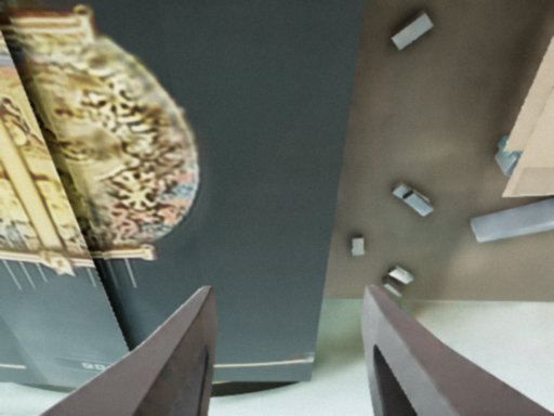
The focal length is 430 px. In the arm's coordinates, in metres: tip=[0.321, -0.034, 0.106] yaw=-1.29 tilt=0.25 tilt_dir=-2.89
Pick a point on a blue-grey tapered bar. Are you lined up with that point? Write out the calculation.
Blue-grey tapered bar: pixel (500, 229)
Where the gripper would land: (287, 122)
Error right in the picture: about 0.163 m
Error up in the picture: about -0.144 m
Picture right, in the arm's axes = (cos(yaw), sin(yaw)) = (cos(-1.29), sin(-1.29)) = (0.277, -0.961)
Picture up, in the arm's axes = (-sin(yaw), cos(yaw)) = (0.961, 0.277)
Move = error right * picture right + error up * picture up = 0.163 * (0.277, -0.961) + (-0.144) * (0.961, 0.277) = (-0.093, -0.197) m
New position = tip + move = (0.321, -0.034) + (-0.093, -0.197) = (0.228, -0.231) m
Distance to move = sqrt((-0.093)^2 + (-0.197)^2) = 0.218 m
Lined up (within 0.02 m)? 0.218 >= 0.02, so no
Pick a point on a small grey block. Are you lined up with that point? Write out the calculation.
Small grey block: pixel (413, 199)
Where the gripper would land: (287, 122)
Error right in the picture: about 0.094 m
Error up in the picture: about -0.120 m
Picture right, in the arm's axes = (cos(yaw), sin(yaw)) = (cos(-1.29), sin(-1.29)) = (0.277, -0.961)
Picture up, in the arm's axes = (-sin(yaw), cos(yaw)) = (0.961, 0.277)
Move = error right * picture right + error up * picture up = 0.094 * (0.277, -0.961) + (-0.120) * (0.961, 0.277) = (-0.089, -0.124) m
New position = tip + move = (0.321, -0.034) + (-0.089, -0.124) = (0.232, -0.158) m
Distance to move = sqrt((-0.089)^2 + (-0.124)^2) = 0.153 m
Lined up (within 0.02 m)? 0.153 >= 0.02, so no
